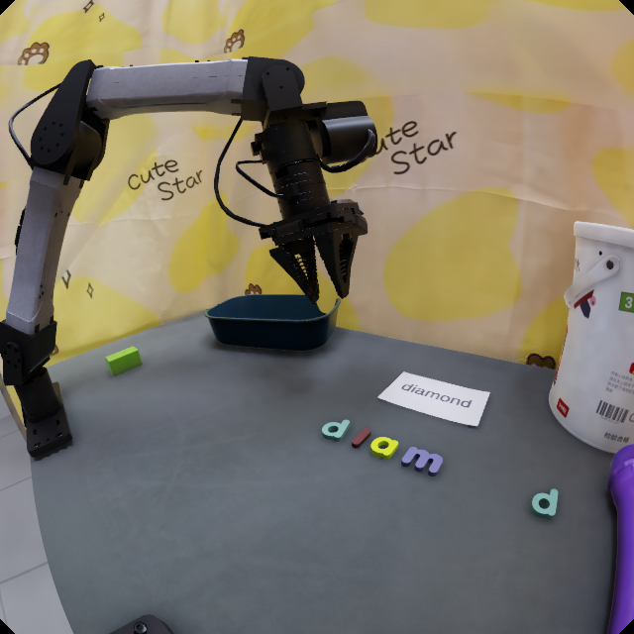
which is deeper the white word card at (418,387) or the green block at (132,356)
green block

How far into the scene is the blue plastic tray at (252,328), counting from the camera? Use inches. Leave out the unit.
20.2

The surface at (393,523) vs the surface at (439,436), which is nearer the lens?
surface at (393,523)

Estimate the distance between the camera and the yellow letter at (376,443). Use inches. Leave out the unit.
11.0

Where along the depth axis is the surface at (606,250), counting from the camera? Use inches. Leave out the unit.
7.3

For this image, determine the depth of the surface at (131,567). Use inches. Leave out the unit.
5.6

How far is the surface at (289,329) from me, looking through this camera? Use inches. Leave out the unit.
19.4

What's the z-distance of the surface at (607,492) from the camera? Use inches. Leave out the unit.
5.9

